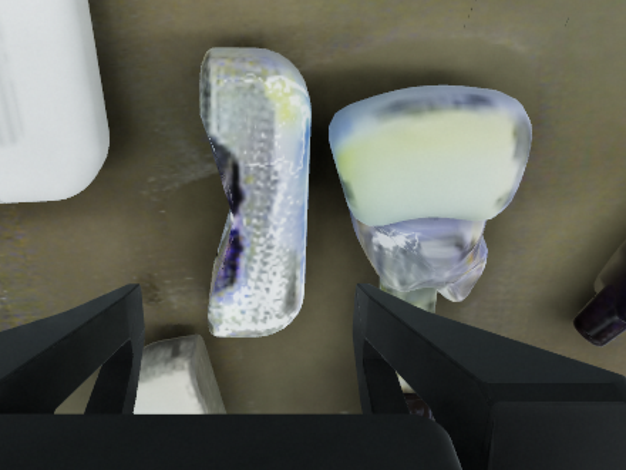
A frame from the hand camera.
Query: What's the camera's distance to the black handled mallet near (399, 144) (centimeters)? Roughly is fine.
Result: 18 centimeters or so.
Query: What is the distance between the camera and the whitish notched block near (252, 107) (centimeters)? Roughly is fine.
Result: The camera is 17 centimeters from the whitish notched block near (252, 107).
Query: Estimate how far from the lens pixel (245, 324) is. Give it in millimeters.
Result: I'd say 204 millimeters.
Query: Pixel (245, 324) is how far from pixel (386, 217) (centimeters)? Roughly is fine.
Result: approx 6 centimeters
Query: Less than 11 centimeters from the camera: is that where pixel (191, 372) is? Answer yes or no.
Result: no
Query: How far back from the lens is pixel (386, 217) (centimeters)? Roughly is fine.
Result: 19 centimeters, roughly.
